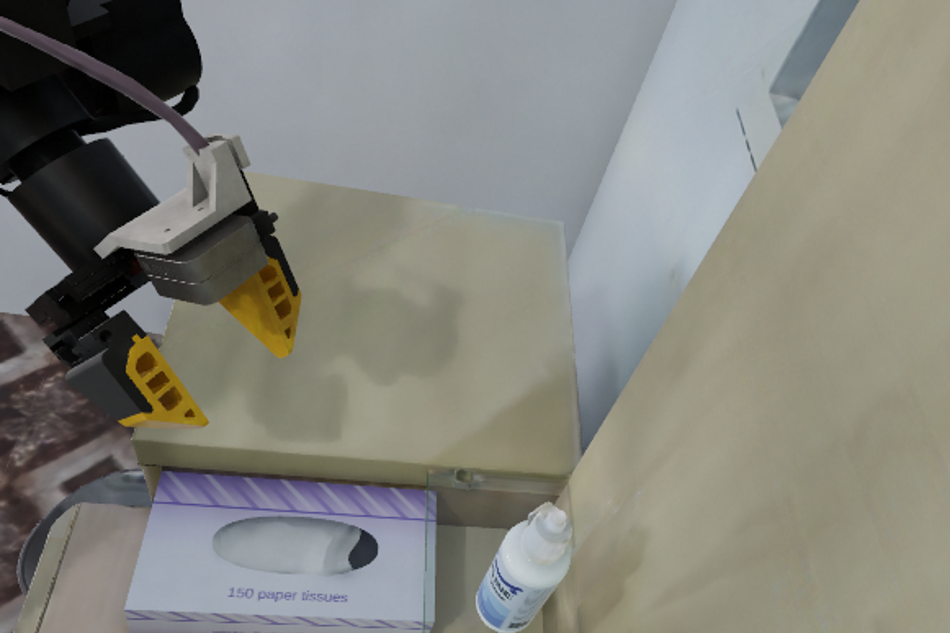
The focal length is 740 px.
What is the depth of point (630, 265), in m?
1.027
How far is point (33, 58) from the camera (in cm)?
31.7
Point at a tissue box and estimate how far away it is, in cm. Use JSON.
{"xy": [340, 612], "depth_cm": 53.2}
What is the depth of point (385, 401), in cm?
60.0
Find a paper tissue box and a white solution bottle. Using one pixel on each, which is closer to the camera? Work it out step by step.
Paper tissue box: at (265, 540), depth ≈ 55.2 cm
White solution bottle: at (519, 591), depth ≈ 45.7 cm
Compare the depths: 45.7 < 55.2
Answer: white solution bottle
